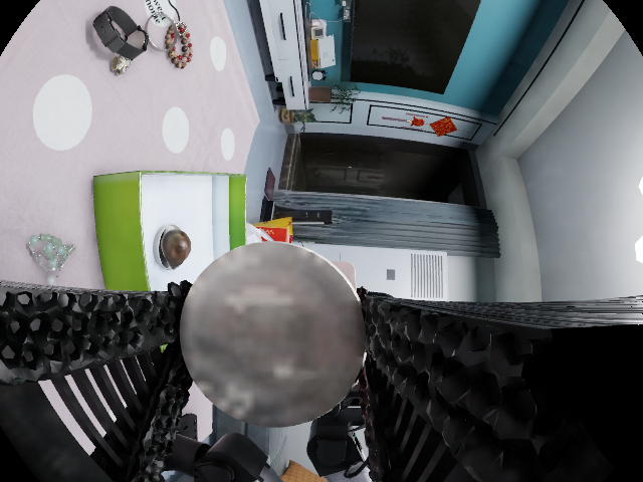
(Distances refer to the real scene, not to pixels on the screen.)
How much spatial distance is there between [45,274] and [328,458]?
0.34m

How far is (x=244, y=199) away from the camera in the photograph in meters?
0.45

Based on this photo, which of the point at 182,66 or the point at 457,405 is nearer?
the point at 457,405

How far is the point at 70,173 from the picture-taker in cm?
14.7

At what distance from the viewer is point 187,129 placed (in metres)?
0.34

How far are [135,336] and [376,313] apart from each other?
0.05 m

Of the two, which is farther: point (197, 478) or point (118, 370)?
point (197, 478)

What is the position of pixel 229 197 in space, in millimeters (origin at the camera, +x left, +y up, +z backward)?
(170, 81, -448)

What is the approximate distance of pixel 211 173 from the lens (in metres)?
0.30

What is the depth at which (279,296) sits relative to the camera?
2.37 inches

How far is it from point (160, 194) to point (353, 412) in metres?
0.38

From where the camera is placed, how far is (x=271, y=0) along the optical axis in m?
1.14

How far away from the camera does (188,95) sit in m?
0.32

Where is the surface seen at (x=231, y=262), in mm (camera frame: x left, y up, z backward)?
(22, -5, -61)

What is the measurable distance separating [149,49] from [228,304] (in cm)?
34.8

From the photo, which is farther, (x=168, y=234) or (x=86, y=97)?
(x=168, y=234)

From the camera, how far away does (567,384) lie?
0.008 m
